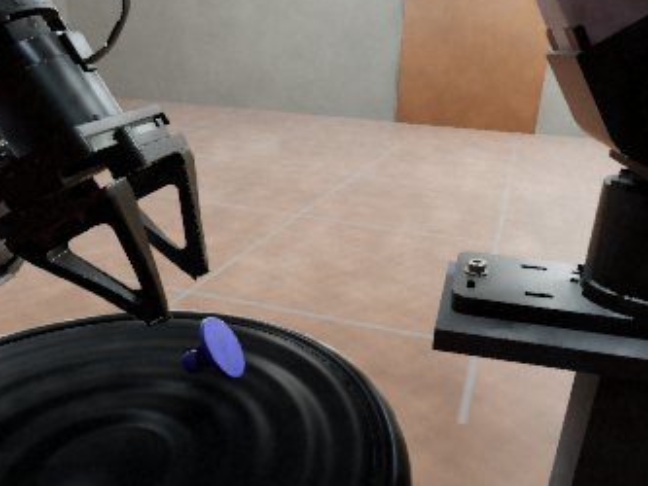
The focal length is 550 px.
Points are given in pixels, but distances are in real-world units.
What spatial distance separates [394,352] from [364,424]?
0.68m

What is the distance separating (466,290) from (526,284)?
0.120 ft

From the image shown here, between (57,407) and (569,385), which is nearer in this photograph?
(57,407)

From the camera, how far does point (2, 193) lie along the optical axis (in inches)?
10.69

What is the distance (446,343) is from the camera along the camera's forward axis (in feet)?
0.85

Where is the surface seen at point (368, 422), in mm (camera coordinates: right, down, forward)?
(27, 105, 308)

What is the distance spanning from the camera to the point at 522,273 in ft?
0.99

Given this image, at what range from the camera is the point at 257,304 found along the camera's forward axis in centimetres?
115.2

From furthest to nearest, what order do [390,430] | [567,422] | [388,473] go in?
[567,422], [390,430], [388,473]

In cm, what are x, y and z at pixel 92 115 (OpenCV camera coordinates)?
(-11.3, -6.1, 29.0)

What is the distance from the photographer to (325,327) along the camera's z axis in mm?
1060

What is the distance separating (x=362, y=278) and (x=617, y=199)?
3.410ft

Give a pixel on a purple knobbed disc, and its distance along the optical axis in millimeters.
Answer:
(213, 335), 338 millimeters

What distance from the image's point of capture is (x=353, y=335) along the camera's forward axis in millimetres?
1032

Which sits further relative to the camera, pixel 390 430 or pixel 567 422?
pixel 567 422

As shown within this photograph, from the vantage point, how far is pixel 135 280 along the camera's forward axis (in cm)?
125.3

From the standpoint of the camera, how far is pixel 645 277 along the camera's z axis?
0.25 metres

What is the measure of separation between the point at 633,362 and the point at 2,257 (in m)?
0.34
